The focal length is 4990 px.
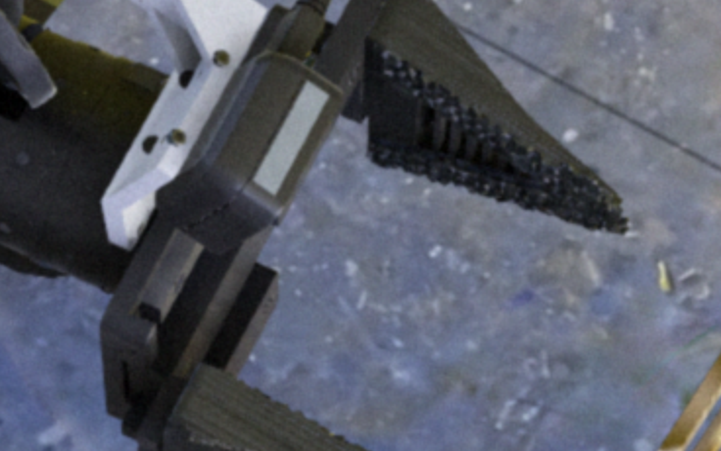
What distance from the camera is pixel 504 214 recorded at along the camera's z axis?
5.593 ft

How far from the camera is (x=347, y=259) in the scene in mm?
1699

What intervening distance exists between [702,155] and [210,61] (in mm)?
524

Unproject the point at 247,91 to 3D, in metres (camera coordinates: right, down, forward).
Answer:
(-0.027, -0.032, 1.204)

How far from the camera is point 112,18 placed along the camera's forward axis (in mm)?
1749

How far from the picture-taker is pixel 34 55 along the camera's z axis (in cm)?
122.6

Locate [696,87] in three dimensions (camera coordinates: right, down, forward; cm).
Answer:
(11.6, -4.8, 172.6)

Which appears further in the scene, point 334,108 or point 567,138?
point 567,138

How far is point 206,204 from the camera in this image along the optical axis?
3.955ft

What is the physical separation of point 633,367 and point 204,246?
46.8cm

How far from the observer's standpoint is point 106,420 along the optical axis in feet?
5.488

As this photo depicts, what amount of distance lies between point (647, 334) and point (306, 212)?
12.5 cm

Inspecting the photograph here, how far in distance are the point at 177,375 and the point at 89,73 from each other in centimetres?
8.2

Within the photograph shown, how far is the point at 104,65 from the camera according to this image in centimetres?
128.8

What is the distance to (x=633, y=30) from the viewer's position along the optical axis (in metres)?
1.738

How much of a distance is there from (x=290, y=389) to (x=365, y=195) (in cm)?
7.8

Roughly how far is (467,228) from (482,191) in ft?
1.255

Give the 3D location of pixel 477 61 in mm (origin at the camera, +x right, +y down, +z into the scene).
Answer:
(30, -42, 1287)

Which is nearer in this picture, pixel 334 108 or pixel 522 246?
pixel 334 108

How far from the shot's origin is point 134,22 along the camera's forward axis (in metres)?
1.747
